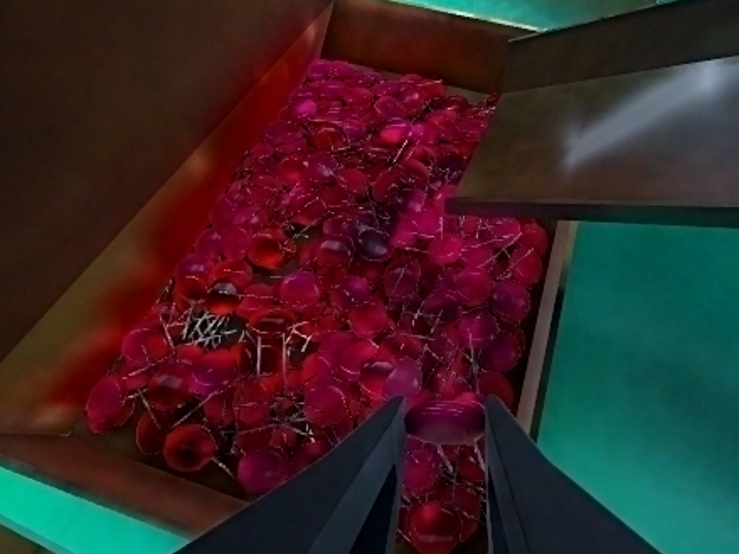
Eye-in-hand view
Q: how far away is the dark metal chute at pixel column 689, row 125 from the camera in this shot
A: I'd say 5.9 centimetres.
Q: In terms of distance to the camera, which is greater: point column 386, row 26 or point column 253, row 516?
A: I'd go with point column 386, row 26.
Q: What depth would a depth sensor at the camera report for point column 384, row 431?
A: It's roughly 7.8 centimetres from the lens.
